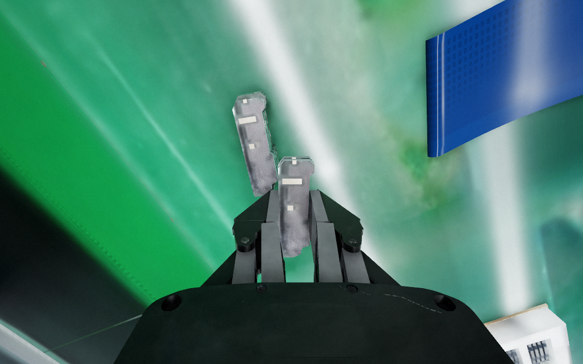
1. What is the Euclidean distance between the blue sheet at (529, 77) and the point at (282, 234)?
about 21.9 cm
2. How far into the scene is the point at (282, 234), counting from the camera?
about 15.2 cm
3. Give the 3D distance separating the point at (326, 260) and the point at (575, 92).
about 24.4 cm
4. How far does the camera sit from the blue sheet at (529, 77)?
about 18.0 cm
5. The point at (326, 260) — depth?
about 9.1 cm
6. Which has more distance from the camera: the point at (575, 92) or the point at (325, 329)?
the point at (575, 92)
